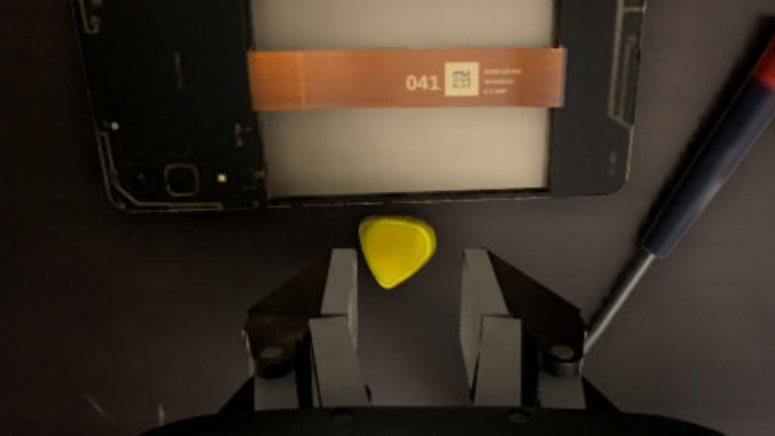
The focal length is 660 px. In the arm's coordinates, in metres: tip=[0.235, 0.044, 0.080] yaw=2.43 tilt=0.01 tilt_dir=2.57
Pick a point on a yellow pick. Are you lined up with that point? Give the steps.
Yellow pick: pixel (389, 264)
Going straight down, the gripper lands at: (404, 245)
Offset right in the image ≈ -0.005 m
Offset up in the image ≈ -0.007 m
Image right, in the arm's axes = (cos(yaw), sin(yaw)) = (cos(2.43), sin(2.43)) = (-0.757, 0.653)
Image up, in the arm's axes = (-sin(yaw), cos(yaw)) = (-0.653, -0.757)
Move = offset right * image right + offset up * image up = -0.005 * (-0.757, 0.653) + (-0.007) * (-0.653, -0.757) = (0.008, 0.002) m
New position = tip + move = (0.235, 0.044) + (0.008, 0.002) = (0.243, 0.046) m
Length of the move = sqrt(0.008^2 + 0.002^2) = 0.008 m
Lined up (within 0.02 m)? 0.008 < 0.02, so yes
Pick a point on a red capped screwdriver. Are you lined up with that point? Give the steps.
Red capped screwdriver: pixel (680, 214)
Going straight down, the gripper lands at: (404, 245)
Offset right in the image ≈ 0.085 m
Offset up in the image ≈ 0.013 m
Image right, in the arm's axes = (cos(yaw), sin(yaw)) = (cos(2.43), sin(2.43)) = (-0.757, 0.653)
Image up, in the arm's axes = (-sin(yaw), cos(yaw)) = (-0.653, -0.757)
Move = offset right * image right + offset up * image up = 0.085 * (-0.757, 0.653) + 0.013 * (-0.653, -0.757) = (-0.073, 0.046) m
New position = tip + move = (0.235, 0.044) + (-0.073, 0.046) = (0.162, 0.090) m
Length of the move = sqrt((-0.073)^2 + 0.046^2) = 0.086 m
Lined up (within 0.02 m)? 0.086 >= 0.02, so no
